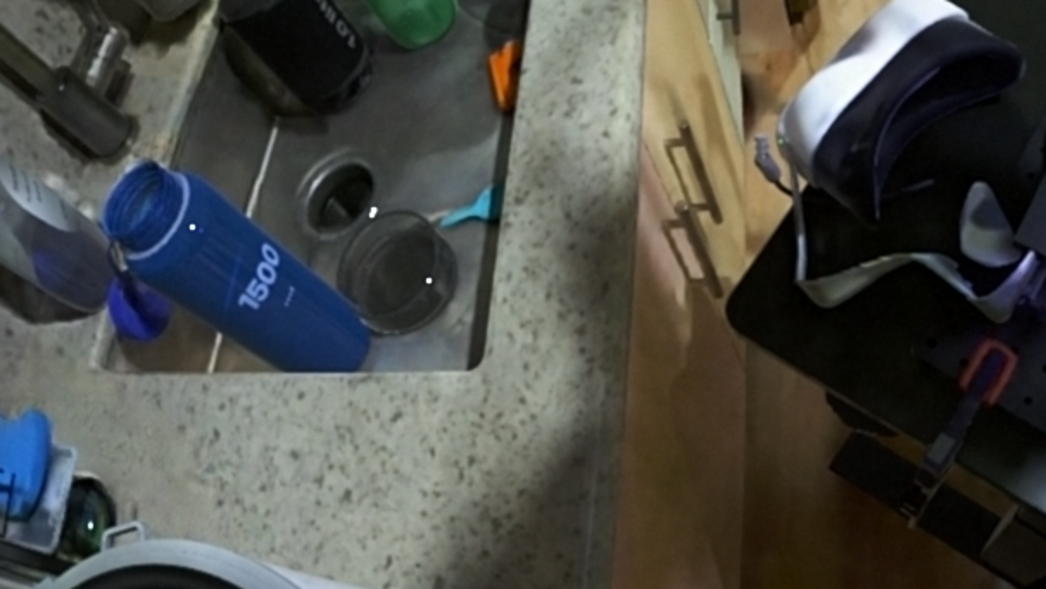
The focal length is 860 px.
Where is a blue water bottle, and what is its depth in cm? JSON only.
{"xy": [197, 275], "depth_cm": 59.6}
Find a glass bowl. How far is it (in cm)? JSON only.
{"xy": [397, 254], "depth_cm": 82.5}
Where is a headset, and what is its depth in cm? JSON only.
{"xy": [908, 52], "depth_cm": 56.2}
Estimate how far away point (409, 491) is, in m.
0.530
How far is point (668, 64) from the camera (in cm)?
89.9
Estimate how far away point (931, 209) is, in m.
0.586
